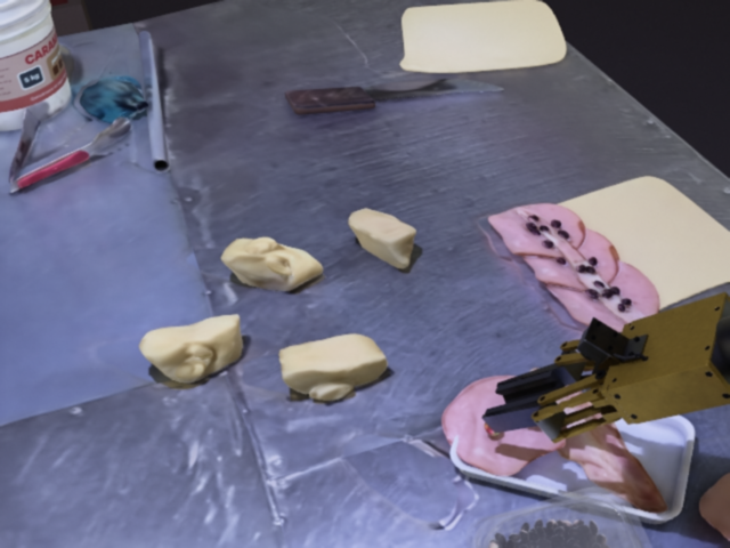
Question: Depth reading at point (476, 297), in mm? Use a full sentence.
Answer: From the lens, point (476, 297) is about 1020 mm away.

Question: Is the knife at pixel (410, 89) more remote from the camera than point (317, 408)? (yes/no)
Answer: Yes.

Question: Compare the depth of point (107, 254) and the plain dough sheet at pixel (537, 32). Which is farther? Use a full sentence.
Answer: When point (107, 254) and the plain dough sheet at pixel (537, 32) are compared by camera distance, the farther is the plain dough sheet at pixel (537, 32).

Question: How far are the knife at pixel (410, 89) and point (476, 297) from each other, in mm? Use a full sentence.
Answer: The distance separating the knife at pixel (410, 89) and point (476, 297) is roughly 501 mm.

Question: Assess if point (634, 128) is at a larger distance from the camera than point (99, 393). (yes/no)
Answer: Yes.

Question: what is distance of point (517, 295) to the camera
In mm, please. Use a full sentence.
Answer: The camera is separated from point (517, 295) by 1018 mm.

